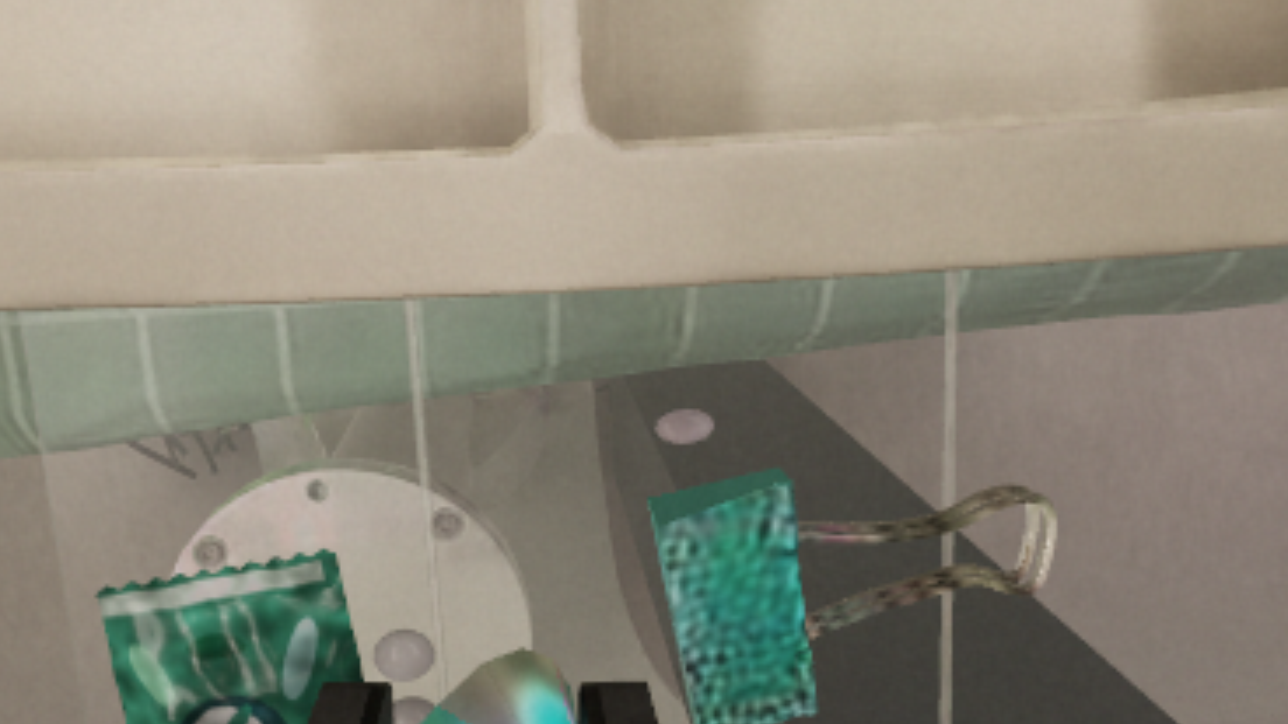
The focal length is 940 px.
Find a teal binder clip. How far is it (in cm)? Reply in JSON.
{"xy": [757, 659], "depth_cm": 13.3}
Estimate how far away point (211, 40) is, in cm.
6.7
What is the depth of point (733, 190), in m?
0.041
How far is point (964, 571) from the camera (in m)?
0.136
